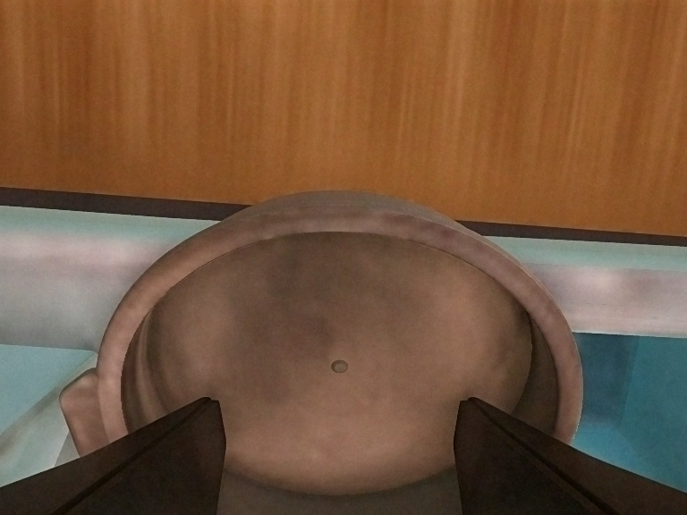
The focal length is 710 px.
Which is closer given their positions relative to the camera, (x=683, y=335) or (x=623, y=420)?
(x=683, y=335)

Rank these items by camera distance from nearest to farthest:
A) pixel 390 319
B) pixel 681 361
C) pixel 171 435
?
pixel 171 435 → pixel 390 319 → pixel 681 361

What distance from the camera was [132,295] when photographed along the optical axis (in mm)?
86

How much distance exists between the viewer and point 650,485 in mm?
60

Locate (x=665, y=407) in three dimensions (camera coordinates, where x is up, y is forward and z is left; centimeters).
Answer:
(-2.8, 13.3, -6.1)

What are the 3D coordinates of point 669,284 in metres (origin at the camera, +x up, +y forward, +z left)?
(-0.004, 0.107, -0.049)

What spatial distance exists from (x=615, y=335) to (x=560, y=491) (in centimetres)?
9.5

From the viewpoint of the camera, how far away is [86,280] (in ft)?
0.348

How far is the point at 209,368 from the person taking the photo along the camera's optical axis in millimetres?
106

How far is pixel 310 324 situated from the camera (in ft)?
0.334

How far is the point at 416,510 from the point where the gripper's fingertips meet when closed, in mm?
20

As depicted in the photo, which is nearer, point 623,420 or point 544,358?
point 544,358

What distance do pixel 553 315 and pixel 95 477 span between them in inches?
2.16

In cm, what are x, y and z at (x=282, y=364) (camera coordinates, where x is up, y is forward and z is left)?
(-1.6, 10.6, 0.9)

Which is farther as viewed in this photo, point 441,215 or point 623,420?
point 623,420

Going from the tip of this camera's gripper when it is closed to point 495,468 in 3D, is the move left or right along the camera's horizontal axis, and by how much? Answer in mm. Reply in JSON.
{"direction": "right", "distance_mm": 18}

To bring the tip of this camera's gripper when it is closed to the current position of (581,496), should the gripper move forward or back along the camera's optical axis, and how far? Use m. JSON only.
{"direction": "back", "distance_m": 0.052}

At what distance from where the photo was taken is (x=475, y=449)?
3.72 inches

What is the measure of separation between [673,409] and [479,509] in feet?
0.189

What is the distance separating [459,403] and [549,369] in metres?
0.019

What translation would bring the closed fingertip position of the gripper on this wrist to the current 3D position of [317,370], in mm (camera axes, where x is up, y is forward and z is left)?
(8, -4, 4)

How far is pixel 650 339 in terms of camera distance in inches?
5.55

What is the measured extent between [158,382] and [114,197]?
0.081 metres

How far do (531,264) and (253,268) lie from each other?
0.042m

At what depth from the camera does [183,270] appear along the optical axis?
3.30 inches

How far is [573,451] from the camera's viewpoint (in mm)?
72

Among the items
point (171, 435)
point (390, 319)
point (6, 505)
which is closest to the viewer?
point (6, 505)
